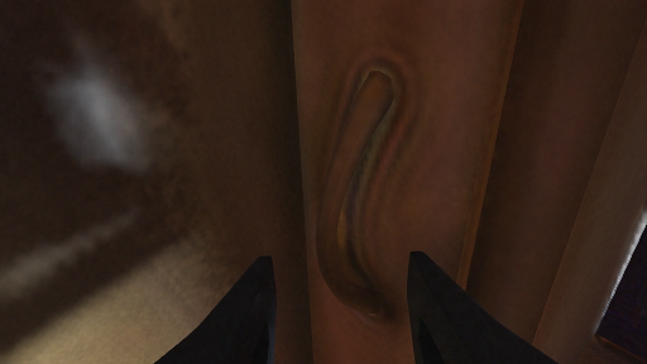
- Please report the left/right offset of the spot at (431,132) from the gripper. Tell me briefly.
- Close to 1.8 cm right.
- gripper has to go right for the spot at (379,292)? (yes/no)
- Yes
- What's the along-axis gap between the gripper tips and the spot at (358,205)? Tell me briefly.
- 2.0 cm more.
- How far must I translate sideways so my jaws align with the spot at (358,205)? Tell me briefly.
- For the spot at (358,205): 0.5 cm right.
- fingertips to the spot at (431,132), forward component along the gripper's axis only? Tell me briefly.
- Something like 0.5 cm.
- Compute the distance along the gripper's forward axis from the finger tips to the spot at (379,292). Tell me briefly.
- The spot at (379,292) is 1.4 cm ahead.
